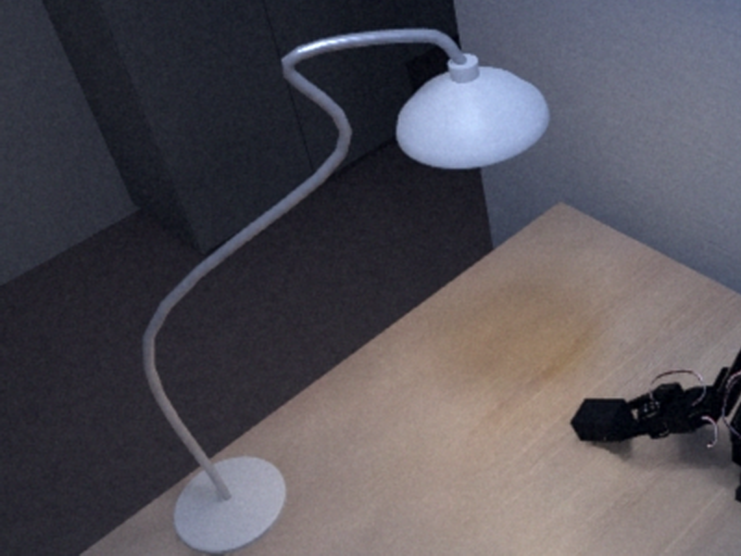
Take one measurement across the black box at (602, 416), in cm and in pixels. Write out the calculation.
Actual size ≈ 6.1 cm
Endpoints: (602, 398), (602, 442)
Size in the image = 442 - 398 = 44 px
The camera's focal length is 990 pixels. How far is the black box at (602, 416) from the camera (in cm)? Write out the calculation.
Depth = focal length · actual size / size in the image = 990 · 6.1 / 44 = 137.2 cm
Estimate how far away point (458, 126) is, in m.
1.035
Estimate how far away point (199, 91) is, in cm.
280.5
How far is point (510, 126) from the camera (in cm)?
104.0
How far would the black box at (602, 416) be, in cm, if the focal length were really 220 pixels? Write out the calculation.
Depth = focal length · actual size / size in the image = 220 · 6.1 / 44 = 30.5 cm
